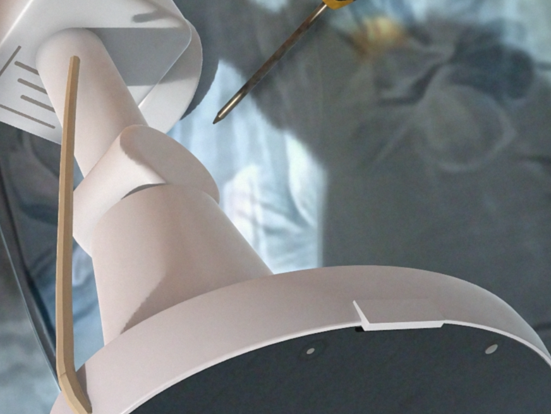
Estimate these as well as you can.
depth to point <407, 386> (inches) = 11.2
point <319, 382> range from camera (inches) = 10.1
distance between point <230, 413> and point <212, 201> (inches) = 4.1
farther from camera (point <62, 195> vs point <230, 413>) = point <62, 195>
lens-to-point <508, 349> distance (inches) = 11.8
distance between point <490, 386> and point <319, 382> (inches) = 3.5
